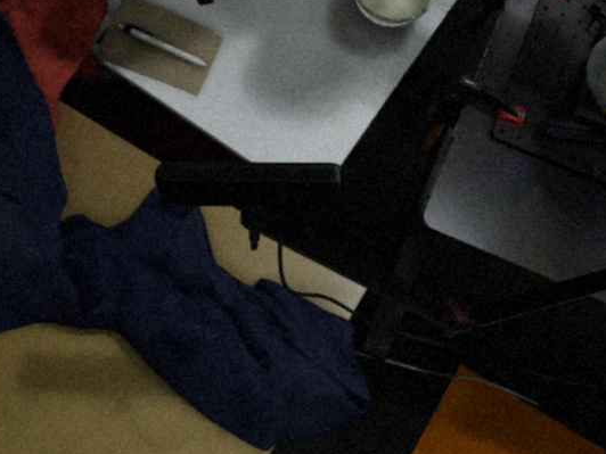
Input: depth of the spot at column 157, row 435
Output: 1.26 m.
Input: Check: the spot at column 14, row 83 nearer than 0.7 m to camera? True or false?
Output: False.
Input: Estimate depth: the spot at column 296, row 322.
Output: 1.28 m.
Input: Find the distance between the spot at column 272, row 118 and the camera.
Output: 1.40 m.
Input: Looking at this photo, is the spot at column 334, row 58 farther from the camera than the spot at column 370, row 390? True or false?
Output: False.
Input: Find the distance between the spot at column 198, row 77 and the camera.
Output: 1.40 m.
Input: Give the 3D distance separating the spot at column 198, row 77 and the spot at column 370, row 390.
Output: 0.91 m.
